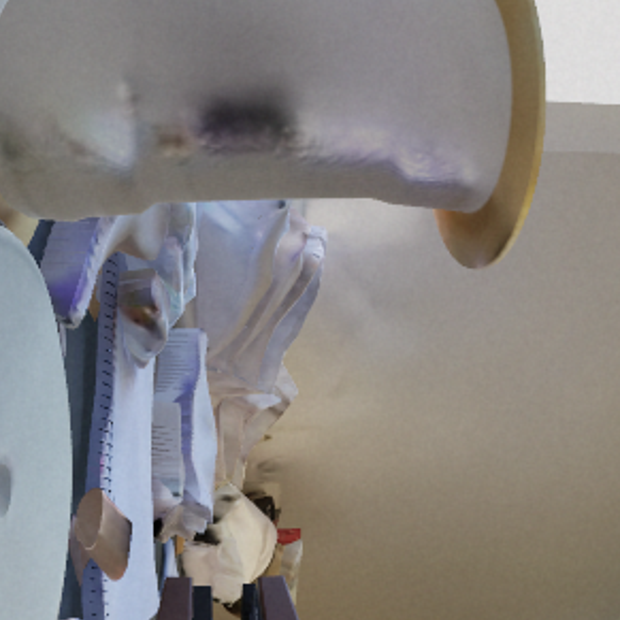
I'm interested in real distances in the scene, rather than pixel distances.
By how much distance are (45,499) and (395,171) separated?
0.445ft

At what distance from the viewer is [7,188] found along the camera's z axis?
0.571ft

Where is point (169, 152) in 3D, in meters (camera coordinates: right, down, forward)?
(-0.039, -0.044, 0.173)

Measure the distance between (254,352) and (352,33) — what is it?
0.66 m

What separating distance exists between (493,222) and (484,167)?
0.02m

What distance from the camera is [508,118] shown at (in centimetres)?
17.5

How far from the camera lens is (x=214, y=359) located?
2.634 feet

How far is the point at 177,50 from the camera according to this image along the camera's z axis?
157mm

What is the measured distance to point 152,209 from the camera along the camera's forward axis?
12.51 inches

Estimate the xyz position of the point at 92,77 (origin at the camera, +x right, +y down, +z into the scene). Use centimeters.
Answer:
(-5.7, -6.0, 15.4)

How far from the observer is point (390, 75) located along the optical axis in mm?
167

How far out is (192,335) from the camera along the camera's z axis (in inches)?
26.52

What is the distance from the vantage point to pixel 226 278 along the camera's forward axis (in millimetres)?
741

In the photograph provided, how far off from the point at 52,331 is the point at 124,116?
2.51 inches

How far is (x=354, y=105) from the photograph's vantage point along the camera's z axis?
0.17m

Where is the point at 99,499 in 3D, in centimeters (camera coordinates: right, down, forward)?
(-9.3, 9.0, 28.0)
